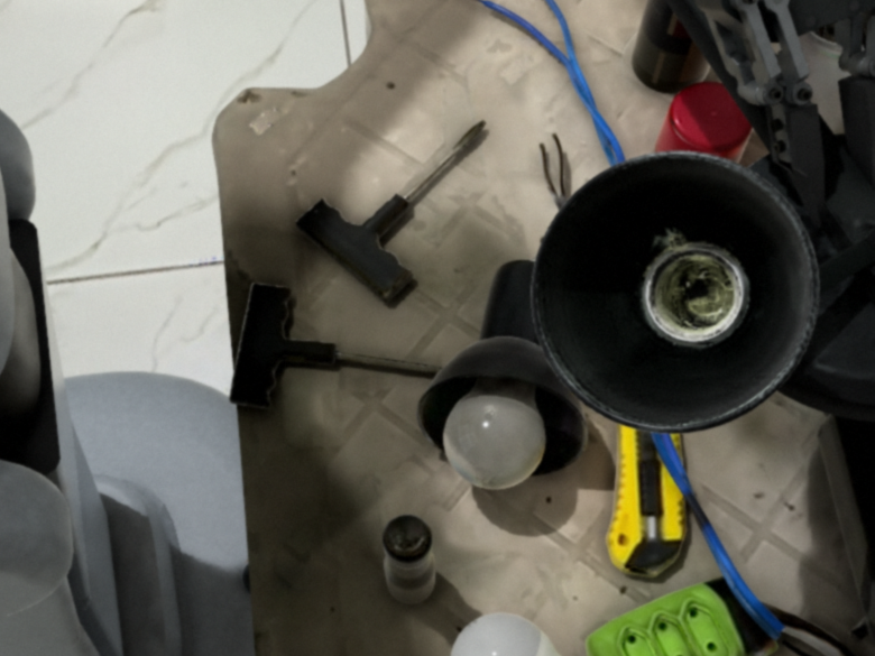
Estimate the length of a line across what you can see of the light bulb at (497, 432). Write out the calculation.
True size ≈ 5.7 cm
Edge pixels: (443, 432), (544, 432)
Size in pixels = 544 - 443 = 101 px
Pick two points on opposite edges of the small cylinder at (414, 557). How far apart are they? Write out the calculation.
True size ≈ 2.8 cm
Edge pixels: (383, 559), (433, 557)
Size in pixels = √((433 - 383)² + (559 - 557)²) = 50 px
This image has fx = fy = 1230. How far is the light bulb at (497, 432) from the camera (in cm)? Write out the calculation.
Depth = focal length × true size / size in pixels = 1230 × 5.7 / 101 = 69.4 cm
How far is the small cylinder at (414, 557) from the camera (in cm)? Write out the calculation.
Depth = focal length × true size / size in pixels = 1230 × 2.8 / 50 = 68.9 cm
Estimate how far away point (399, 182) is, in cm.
84.1
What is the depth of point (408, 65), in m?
0.877
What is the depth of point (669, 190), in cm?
46.0
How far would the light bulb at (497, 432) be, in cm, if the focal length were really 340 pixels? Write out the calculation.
Depth = focal length × true size / size in pixels = 340 × 5.7 / 101 = 19.2 cm
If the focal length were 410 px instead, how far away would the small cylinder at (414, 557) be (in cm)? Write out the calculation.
Depth = focal length × true size / size in pixels = 410 × 2.8 / 50 = 23.0 cm
